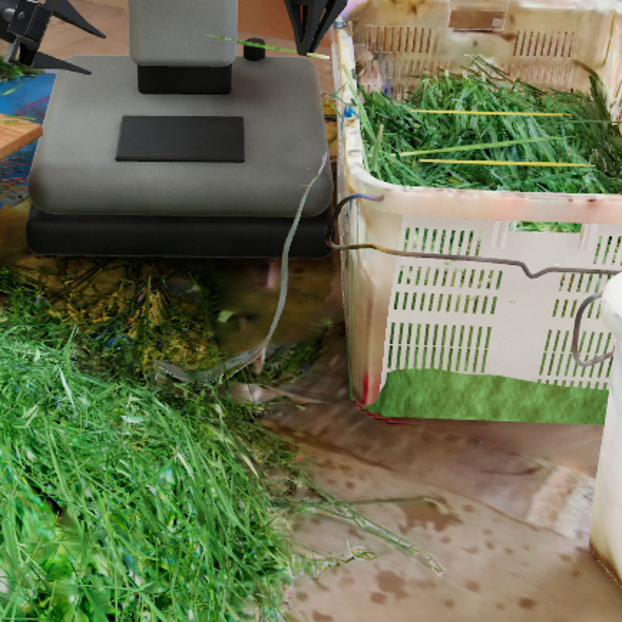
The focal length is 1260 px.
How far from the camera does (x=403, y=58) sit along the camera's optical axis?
6.961ft

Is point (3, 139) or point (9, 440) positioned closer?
point (9, 440)

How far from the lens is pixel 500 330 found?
1.668 meters

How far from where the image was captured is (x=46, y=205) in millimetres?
1915

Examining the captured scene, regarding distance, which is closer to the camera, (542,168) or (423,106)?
(542,168)

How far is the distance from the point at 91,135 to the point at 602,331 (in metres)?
0.846

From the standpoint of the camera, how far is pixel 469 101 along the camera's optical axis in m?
2.046

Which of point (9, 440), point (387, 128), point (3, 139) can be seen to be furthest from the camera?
point (387, 128)

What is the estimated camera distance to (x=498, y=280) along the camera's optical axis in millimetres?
1643

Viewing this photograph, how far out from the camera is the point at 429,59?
2125 mm

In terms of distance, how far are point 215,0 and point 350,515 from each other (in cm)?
82.0

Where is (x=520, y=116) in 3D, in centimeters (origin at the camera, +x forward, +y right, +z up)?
(204.8, 33.0, 30.8)

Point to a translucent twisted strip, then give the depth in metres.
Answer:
(244,357), 1.755 metres

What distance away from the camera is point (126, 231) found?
1942 mm

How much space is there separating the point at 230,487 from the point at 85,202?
1.881ft

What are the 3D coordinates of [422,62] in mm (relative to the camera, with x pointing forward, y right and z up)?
(2127, 182, 413)

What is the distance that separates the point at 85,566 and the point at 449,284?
23.78 inches

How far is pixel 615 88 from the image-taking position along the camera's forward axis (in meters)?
2.060
